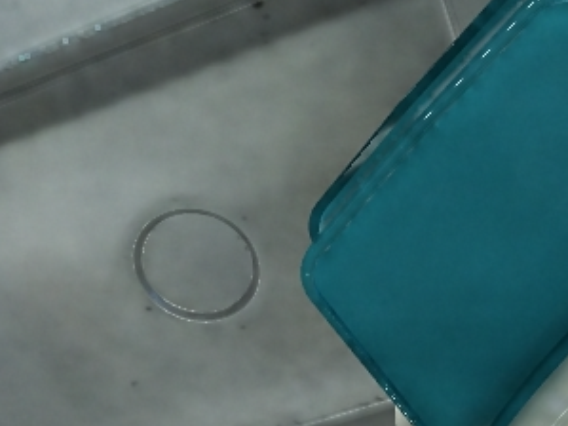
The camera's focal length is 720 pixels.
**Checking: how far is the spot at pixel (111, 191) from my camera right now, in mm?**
234

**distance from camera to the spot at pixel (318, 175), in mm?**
221

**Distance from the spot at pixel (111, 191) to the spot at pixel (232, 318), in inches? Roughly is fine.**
2

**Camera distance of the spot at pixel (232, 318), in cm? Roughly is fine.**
25

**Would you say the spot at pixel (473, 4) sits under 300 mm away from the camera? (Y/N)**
Y

